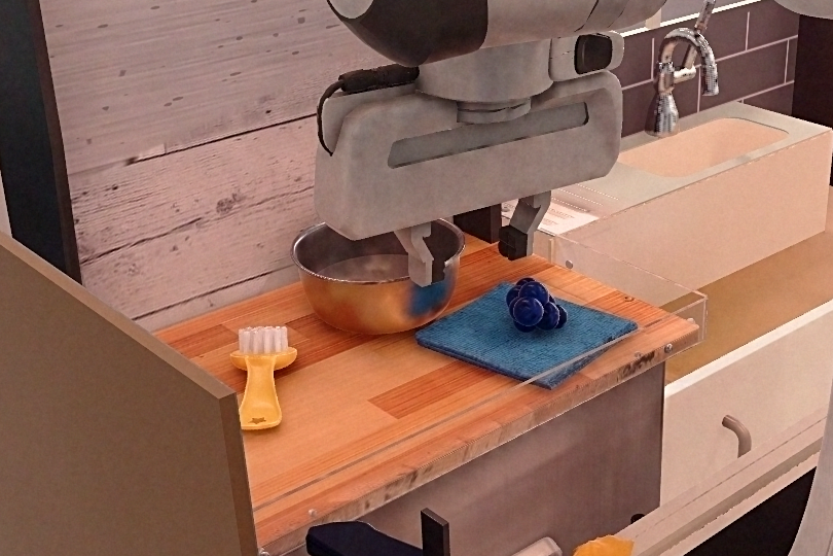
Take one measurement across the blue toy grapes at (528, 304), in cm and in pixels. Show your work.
Actual size ≈ 3.8 cm
Edges: (513, 286), (550, 330)
Size in pixels = √((550 − 513)² + (330 − 286)²) = 57 px
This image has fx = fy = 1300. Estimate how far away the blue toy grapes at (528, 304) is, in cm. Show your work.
Depth = focal length × actual size / size in pixels = 1300 × 3.8 / 57 = 86.7 cm
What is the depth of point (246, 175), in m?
0.868
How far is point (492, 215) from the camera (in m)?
0.976
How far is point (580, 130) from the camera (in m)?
0.790
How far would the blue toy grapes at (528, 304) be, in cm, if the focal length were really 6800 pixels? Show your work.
Depth = focal length × actual size / size in pixels = 6800 × 3.8 / 57 = 453.3 cm
